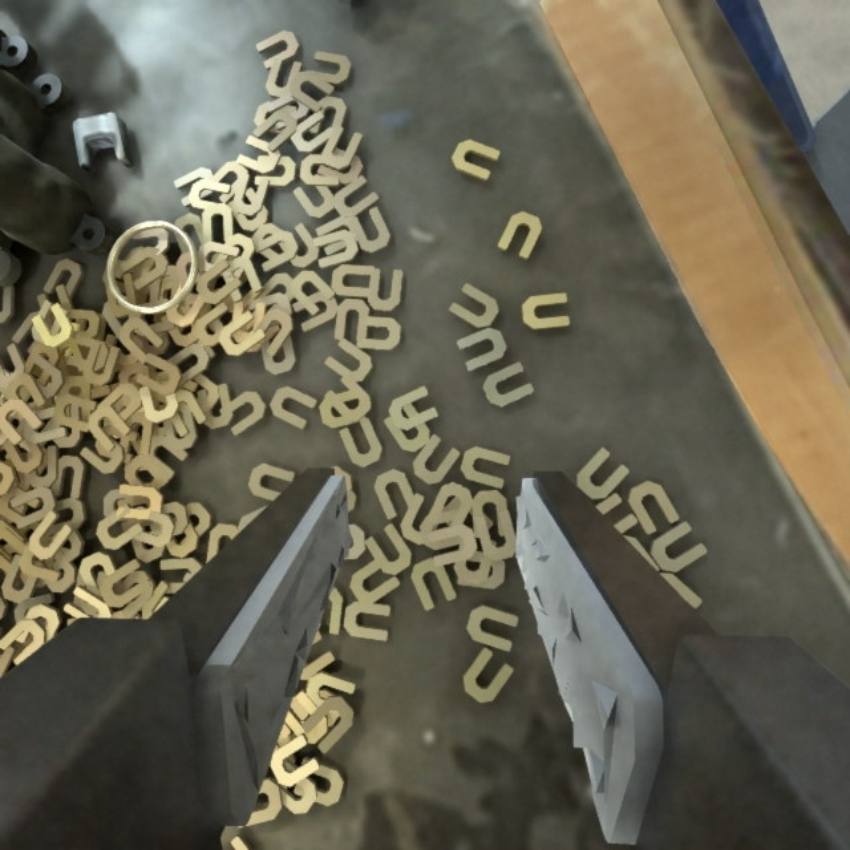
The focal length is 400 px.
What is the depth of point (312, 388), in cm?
11.2
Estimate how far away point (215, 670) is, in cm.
2.9
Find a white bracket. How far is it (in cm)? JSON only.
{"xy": [116, 130], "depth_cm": 12.0}
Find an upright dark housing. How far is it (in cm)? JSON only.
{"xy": [45, 218], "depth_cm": 11.1}
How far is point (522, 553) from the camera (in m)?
0.063
